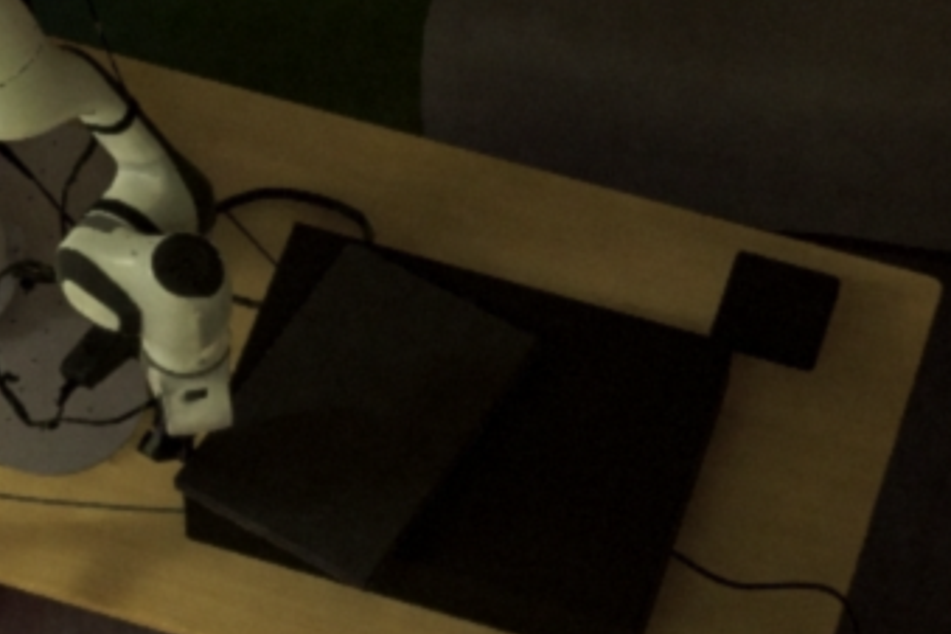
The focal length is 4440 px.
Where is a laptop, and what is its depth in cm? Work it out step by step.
Pixel: (394, 368)
Edges: (268, 350), (446, 476)
Span in the image = √((446 - 268)² + (476 - 350)²) = 218 px
Real span ≈ 23.2 cm
Depth = focal length · real span / span in the image = 4440 · 23.2 / 218 = 472.5 cm
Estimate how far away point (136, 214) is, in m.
4.26
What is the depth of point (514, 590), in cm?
443.6
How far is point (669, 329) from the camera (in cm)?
459.5
